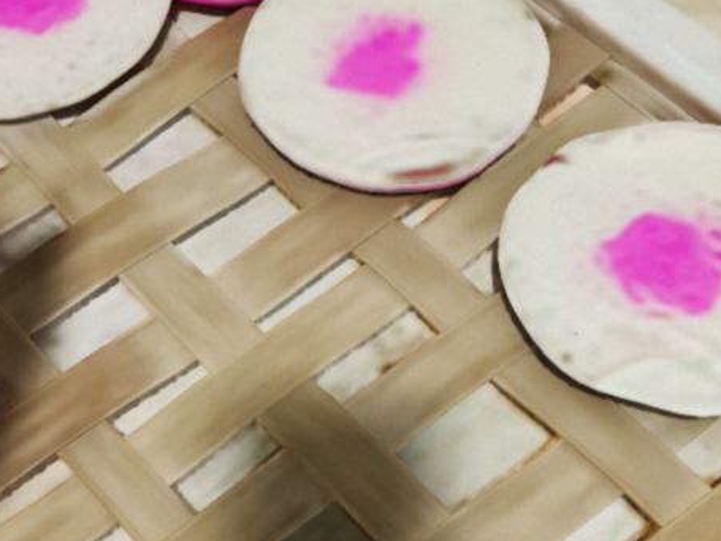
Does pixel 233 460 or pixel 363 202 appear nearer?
pixel 233 460

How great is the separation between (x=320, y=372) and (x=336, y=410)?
21 millimetres

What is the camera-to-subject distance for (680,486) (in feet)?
1.040

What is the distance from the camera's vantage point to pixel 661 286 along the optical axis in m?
0.330

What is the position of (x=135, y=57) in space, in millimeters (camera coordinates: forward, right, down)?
(380, -62, -59)

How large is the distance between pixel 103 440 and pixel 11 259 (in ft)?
0.224

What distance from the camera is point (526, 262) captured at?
0.335 metres

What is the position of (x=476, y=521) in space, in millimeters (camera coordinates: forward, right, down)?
(312, 26, 57)

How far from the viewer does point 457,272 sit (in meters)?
0.350

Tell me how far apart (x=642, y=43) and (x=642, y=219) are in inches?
2.23

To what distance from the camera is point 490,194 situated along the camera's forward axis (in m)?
0.362

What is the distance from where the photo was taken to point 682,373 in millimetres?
317

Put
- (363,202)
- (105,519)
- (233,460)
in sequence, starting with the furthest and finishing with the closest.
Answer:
(363,202) > (233,460) > (105,519)

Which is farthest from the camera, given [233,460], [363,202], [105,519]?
[363,202]

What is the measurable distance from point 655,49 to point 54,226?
0.167 meters

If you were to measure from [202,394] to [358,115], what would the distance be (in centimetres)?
8.6

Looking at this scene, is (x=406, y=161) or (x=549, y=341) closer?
(x=549, y=341)

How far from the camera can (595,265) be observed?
33.4 centimetres

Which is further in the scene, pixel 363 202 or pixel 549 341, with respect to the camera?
pixel 363 202

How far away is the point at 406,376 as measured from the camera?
0.334m

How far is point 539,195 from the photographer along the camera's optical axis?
34.6 cm

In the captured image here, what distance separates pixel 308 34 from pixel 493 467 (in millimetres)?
130

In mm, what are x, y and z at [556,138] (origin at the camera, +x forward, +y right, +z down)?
(371, 52, -35)
